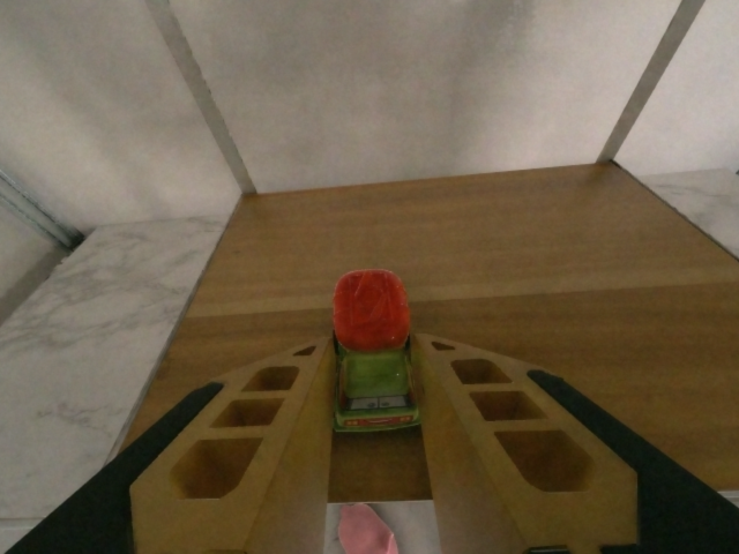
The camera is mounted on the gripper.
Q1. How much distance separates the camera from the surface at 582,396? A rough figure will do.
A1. roughly 0.05 m

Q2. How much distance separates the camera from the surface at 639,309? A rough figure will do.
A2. roughly 0.13 m

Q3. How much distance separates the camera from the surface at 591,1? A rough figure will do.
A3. roughly 0.30 m

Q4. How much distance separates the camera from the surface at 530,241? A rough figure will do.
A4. roughly 0.16 m

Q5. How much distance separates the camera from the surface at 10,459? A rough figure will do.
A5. roughly 0.25 m

